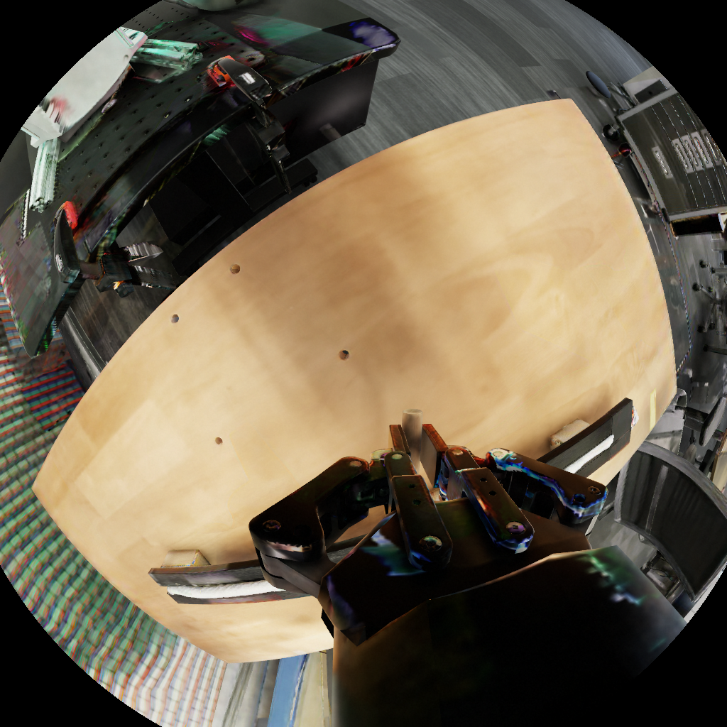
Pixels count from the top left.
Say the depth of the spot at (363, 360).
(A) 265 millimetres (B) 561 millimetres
A
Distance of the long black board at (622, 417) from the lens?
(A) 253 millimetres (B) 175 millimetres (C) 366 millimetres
A
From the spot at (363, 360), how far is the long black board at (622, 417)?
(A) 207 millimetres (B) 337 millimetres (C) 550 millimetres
B
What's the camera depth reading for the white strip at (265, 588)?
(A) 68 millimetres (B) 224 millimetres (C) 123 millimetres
B
